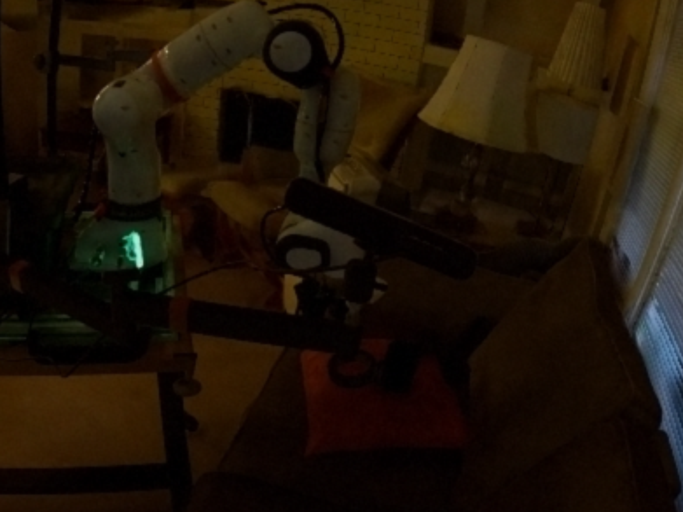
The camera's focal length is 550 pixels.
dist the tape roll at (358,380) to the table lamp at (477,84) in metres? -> Around 1.24 meters.
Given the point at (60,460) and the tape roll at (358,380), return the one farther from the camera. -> The point at (60,460) is farther.
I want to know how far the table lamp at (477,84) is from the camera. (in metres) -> Somewhere near 1.87 meters.
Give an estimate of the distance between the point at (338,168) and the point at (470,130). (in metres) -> I'd say 0.49 meters.
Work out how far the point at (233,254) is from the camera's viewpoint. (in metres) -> The depth is 2.80 meters.
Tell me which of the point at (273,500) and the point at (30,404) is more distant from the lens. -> The point at (30,404) is deeper.
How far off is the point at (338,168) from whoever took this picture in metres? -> The point at (338,168) sits about 1.88 meters away.
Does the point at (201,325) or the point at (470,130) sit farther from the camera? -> The point at (470,130) sits farther back.
